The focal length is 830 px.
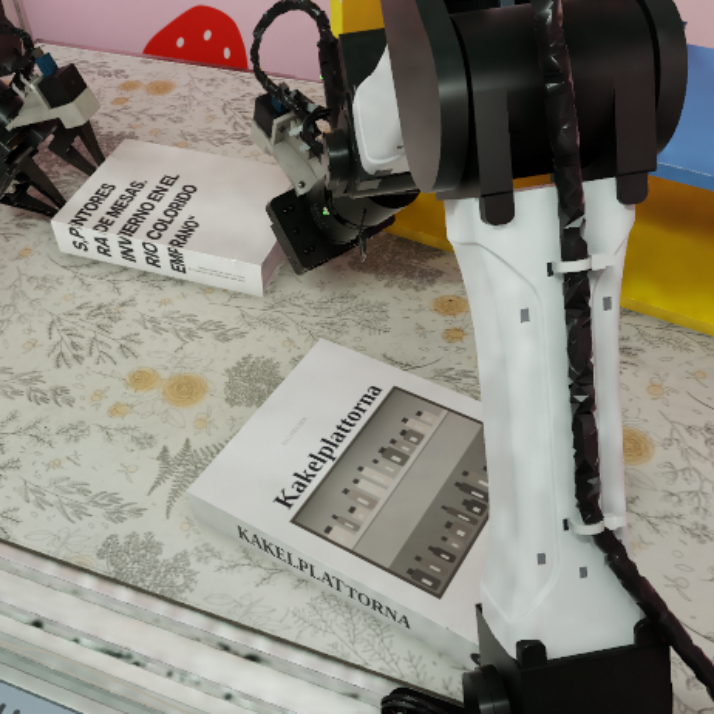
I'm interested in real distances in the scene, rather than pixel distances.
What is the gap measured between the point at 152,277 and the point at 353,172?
314 mm

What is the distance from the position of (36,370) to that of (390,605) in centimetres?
38.8

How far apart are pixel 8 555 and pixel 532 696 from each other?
0.401 metres

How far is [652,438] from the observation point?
655 millimetres

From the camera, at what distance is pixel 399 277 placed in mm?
796

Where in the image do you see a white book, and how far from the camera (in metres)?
[176,195], 0.826 metres

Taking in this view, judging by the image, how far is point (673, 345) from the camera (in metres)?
0.727

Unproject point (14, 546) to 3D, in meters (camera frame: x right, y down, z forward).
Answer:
(-0.255, 0.140, 0.593)

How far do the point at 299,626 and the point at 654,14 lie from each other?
402 mm

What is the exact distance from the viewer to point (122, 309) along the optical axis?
77.0 centimetres

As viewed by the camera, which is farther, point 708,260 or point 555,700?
point 708,260

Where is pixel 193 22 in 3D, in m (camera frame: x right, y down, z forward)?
(-0.214, -0.433, 1.115)

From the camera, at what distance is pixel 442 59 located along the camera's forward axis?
30.1 centimetres

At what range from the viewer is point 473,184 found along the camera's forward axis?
0.317 metres

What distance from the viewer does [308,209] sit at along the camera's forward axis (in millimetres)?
707

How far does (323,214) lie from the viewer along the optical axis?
0.685m

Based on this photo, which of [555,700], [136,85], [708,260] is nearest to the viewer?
[555,700]

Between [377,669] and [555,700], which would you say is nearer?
[555,700]
